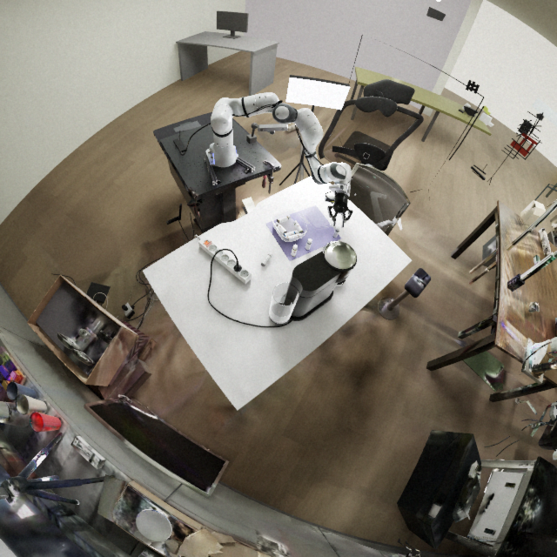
[request] Could you tell me how far apart the black coffee machine seen at x=312, y=272 and the point at x=186, y=172 really are (m)?
[reply] 1.07 meters
[request] Which is nearest the camera out of the black rectangular panel seen at x=165, y=452 and the tripod seen at x=31, y=485?
[reply] the tripod
[request] Need the closer of the point at x=354, y=231 and the office chair seen at x=378, y=138 to the camera.
[reply] the point at x=354, y=231
[request] What distance is the black coffee machine seen at x=312, y=272 from the camera at (m)?
[reply] 1.04 meters
[request] ok so the big carton seen at x=80, y=319 and the point at x=43, y=493, which one is further away from the camera in this shot
[reply] the big carton seen at x=80, y=319
[request] depth of the point at x=211, y=299
Report lengths in m.
[reply] 1.26 meters
[request] Next, the distance between the tripod seen at x=31, y=485 and the office chair seen at x=378, y=138. Report lengths in m.
[reply] 3.03 meters
[request] Of the point at x=135, y=499 and the point at x=186, y=172, which lies nearer to the camera?
[reply] the point at x=135, y=499
